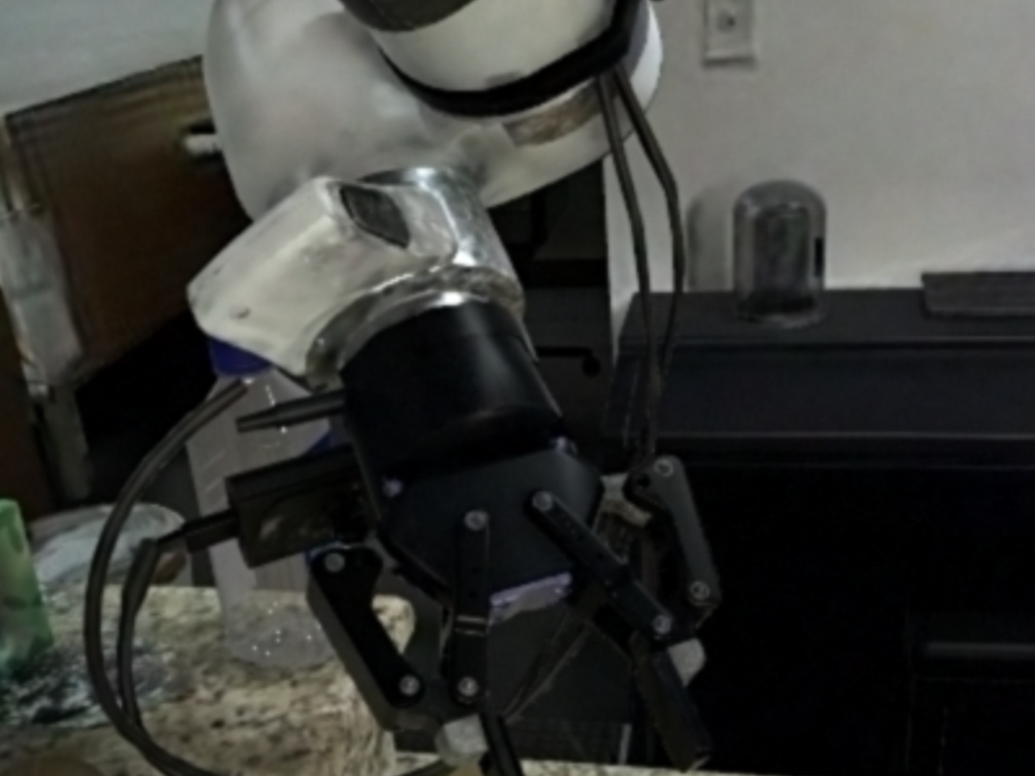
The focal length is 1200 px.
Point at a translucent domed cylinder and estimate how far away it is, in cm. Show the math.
Pixel: (759, 291)
Edge pixels: (780, 179), (780, 320)
Span in the image = 320 − 179 = 141 px
Physical span ≈ 17.8 cm
Distance from the camera = focal length × physical span / span in the image = 1200 × 17.8 / 141 = 151.5 cm
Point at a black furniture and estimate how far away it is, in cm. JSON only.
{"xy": [1002, 598], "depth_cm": 149.7}
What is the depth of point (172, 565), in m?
2.13
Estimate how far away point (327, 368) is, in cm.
44.4
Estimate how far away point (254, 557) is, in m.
0.49
